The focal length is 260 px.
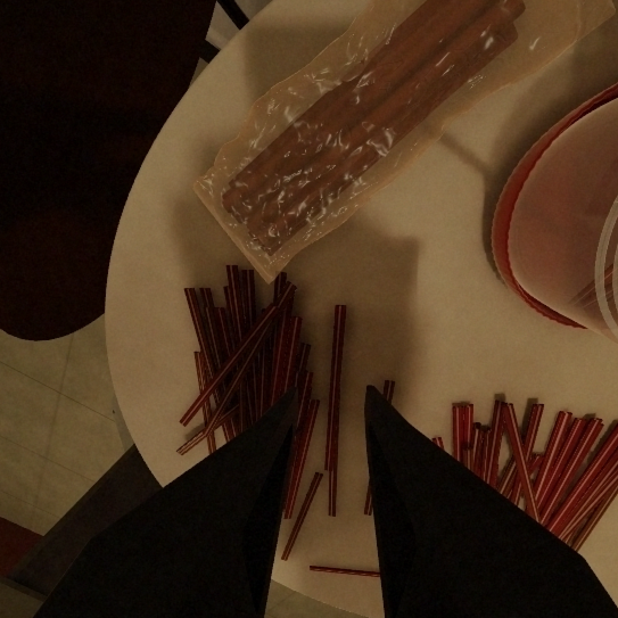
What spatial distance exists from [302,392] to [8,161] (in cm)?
37.1

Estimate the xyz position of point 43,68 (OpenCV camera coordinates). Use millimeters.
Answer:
(-243, -224, 271)

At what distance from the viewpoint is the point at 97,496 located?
370 millimetres

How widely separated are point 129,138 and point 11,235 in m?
0.172

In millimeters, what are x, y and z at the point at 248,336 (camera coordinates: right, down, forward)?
(-31, 16, 146)

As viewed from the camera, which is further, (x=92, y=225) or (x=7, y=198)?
(x=92, y=225)

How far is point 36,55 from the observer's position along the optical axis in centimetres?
26.3

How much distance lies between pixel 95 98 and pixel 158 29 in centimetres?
10.2

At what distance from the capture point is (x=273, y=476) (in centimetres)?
8.9

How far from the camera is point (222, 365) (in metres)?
0.161

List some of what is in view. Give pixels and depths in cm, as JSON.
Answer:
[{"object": "brown straw", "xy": [290, 540], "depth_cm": 22.3}]

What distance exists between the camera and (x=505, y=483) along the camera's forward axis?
6.01 inches

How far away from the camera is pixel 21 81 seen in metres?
0.266

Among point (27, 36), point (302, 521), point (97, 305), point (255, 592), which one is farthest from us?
point (97, 305)

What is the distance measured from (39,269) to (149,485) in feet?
1.086

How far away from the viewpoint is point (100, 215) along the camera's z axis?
0.371 m

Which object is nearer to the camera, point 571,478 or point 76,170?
point 571,478

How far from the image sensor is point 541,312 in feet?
0.325
